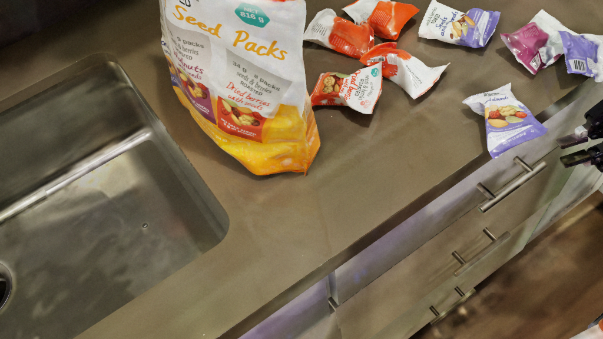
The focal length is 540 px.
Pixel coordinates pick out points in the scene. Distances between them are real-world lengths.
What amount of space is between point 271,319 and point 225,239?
117 mm

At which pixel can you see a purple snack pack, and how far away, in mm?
(516, 129), 649 mm

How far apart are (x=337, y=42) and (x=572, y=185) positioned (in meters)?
0.794

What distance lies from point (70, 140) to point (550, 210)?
1076 millimetres

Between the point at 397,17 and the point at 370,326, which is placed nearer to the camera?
the point at 397,17

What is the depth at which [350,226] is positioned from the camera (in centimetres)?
63.1

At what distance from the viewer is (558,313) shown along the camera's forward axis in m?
1.448

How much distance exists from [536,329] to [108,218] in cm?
113.0

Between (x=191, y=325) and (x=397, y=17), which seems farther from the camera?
(x=397, y=17)

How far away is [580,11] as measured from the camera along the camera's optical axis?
78.5 cm

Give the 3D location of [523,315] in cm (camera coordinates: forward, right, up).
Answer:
(145.3, 59.6, -39.4)

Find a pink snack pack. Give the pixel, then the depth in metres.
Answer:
(533, 46), 0.724 metres

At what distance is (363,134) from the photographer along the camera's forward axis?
2.302ft

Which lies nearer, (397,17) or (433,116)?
(433,116)

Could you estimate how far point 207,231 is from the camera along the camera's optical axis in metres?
0.895

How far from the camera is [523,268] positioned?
5.003ft

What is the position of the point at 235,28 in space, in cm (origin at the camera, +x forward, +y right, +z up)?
(50.9, -6.2, 13.3)

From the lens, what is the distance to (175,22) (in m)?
0.548

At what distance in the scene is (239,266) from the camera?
0.617 metres
